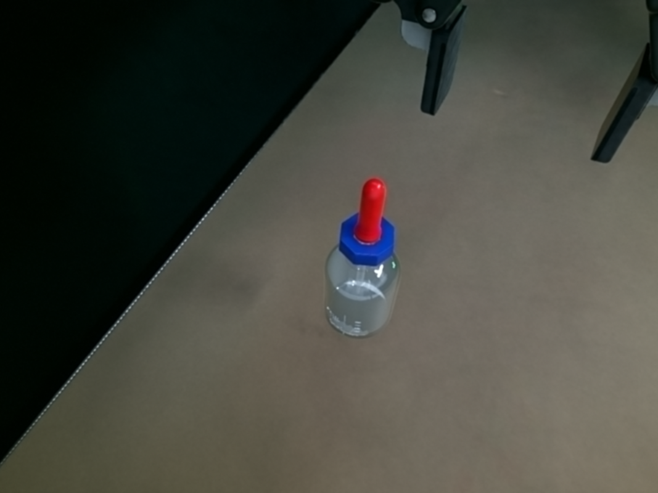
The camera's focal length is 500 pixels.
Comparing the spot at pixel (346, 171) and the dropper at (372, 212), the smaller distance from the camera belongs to the dropper at (372, 212).
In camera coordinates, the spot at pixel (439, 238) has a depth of 44.7 cm.
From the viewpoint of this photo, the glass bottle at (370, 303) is 34.1 cm away.
